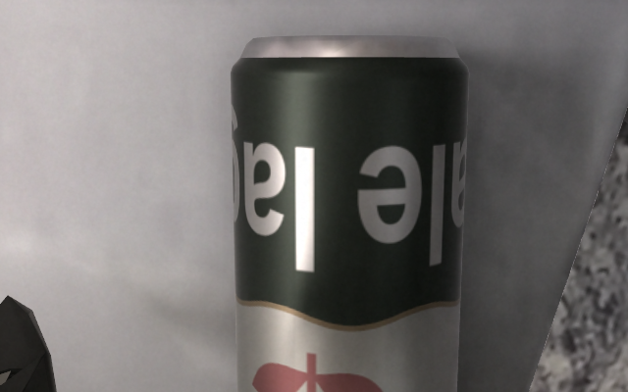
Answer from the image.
Sideways distance, fingertips to point (417, 149)?
Answer: Right: 14 mm.
Estimate the left/right move needed to align the gripper with point (185, 41).
(1) right: 44 mm (2) left: 44 mm
Answer: (2)
to point at point (296, 113) how must the gripper move in left right and up down
(1) left: 11 mm, up: 26 mm (2) left: 11 mm, down: 26 mm
Answer: (1)
